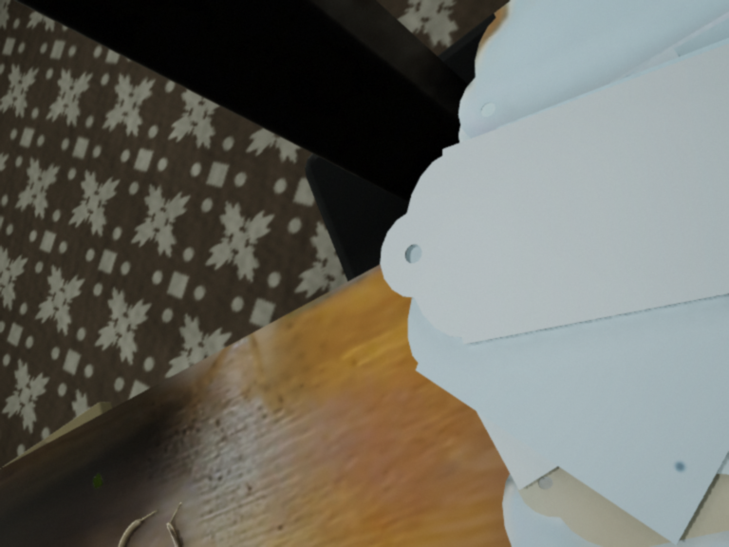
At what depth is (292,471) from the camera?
31.6 centimetres

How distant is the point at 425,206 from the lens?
8.70 inches

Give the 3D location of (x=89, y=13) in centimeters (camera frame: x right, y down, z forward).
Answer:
(-22.5, -21.3, 59.7)

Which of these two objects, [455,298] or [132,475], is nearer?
[455,298]

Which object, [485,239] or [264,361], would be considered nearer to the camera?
[485,239]

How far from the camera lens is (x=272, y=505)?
0.318m

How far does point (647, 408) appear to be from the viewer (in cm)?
17.4

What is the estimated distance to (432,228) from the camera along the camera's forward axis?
0.218m

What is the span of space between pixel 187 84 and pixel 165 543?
48.3 centimetres

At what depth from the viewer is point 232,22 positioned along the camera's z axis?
0.658 metres

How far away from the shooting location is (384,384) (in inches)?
11.75

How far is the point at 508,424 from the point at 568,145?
7.7cm

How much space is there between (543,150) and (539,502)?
0.094m

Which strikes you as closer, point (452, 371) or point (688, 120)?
point (688, 120)

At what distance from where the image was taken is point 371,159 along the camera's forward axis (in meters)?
0.939

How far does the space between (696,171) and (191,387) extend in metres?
0.258

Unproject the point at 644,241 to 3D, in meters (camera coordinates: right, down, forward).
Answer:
(0.069, -0.008, 0.179)
